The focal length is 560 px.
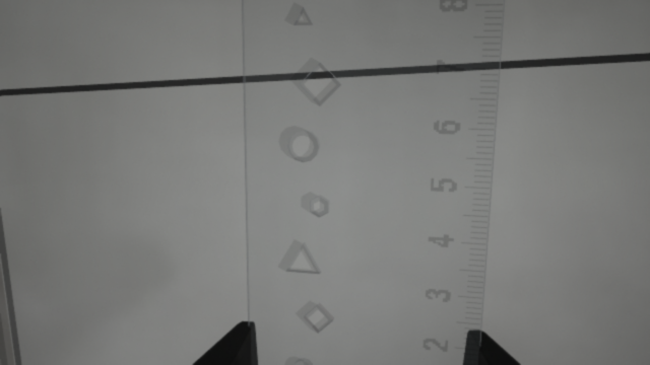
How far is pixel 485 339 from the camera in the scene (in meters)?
0.105

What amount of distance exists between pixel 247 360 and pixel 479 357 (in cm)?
4.3

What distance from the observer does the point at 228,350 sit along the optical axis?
97mm

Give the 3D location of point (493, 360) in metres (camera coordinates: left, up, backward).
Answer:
(-0.029, -0.030, -0.095)

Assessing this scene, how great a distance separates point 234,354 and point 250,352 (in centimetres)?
1.4

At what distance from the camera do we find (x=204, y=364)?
0.091m

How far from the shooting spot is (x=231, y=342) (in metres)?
0.101

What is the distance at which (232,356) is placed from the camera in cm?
9.5

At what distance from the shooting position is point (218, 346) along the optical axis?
9.9 centimetres

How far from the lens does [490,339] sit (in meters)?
0.105

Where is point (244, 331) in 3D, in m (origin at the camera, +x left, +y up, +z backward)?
(0.015, -0.028, -0.107)

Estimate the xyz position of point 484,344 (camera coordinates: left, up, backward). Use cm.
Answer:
(-2.9, -3.0, -10.2)

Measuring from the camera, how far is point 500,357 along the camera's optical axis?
0.096 metres

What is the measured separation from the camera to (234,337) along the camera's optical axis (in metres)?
0.104
